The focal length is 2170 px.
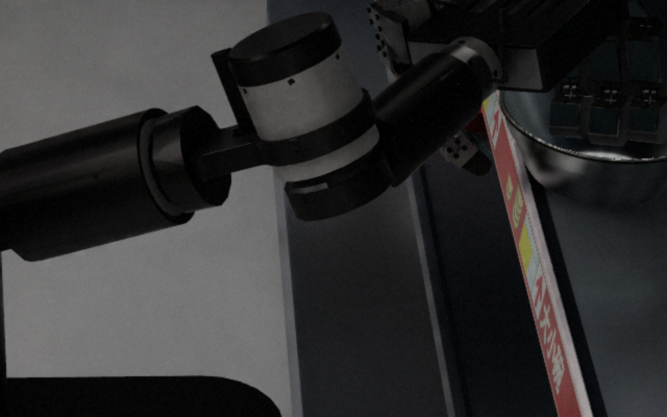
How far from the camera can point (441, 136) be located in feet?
4.34

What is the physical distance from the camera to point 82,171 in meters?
1.29

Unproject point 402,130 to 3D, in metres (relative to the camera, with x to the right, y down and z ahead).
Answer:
(0.041, -0.046, 1.293)

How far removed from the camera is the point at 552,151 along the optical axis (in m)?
1.50

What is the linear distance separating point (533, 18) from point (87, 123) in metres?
2.07

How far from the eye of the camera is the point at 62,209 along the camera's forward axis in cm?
129.9

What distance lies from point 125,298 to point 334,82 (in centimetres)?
180.2

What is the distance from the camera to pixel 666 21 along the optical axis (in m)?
1.51

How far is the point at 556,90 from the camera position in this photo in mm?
1570

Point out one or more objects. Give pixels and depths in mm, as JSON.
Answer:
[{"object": "red price strip", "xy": [542, 270], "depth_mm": 1477}]

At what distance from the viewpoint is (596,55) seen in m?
1.53

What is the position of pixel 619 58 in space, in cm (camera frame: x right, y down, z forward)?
(20.1, -10.5, 152.7)

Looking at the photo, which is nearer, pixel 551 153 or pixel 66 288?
pixel 551 153

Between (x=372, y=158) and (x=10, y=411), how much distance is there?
97.1cm

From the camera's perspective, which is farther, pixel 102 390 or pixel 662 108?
pixel 102 390

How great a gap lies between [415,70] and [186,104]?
84.60 inches

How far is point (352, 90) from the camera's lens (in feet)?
4.09

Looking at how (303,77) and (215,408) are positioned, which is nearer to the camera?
(303,77)
